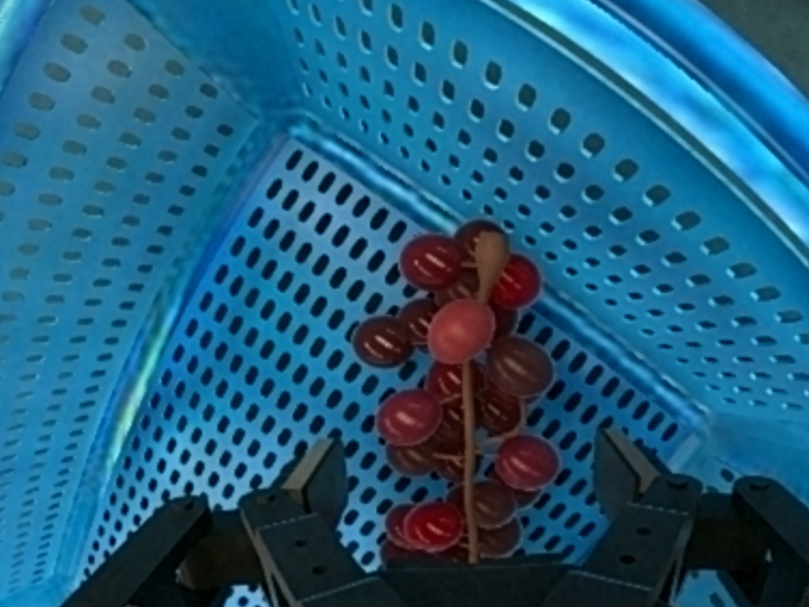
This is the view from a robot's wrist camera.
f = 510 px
[INFO] gripper-frame in-plane TCP move to the spot at (313,360) (m; count right and down as positive): [-0.054, -0.026]
[INFO] gripper line-up move for the spot at (300,175) (m; use signs: + is right and down): [-0.057, -0.090]
[INFO] forward reach from the gripper tips to the spot at (349,435) (m): 0.024
[INFO] L/R of the spot at (349,435) w.r.t. gripper: left
[INFO] fingertip plane to the spot at (313,360) (m): 0.024
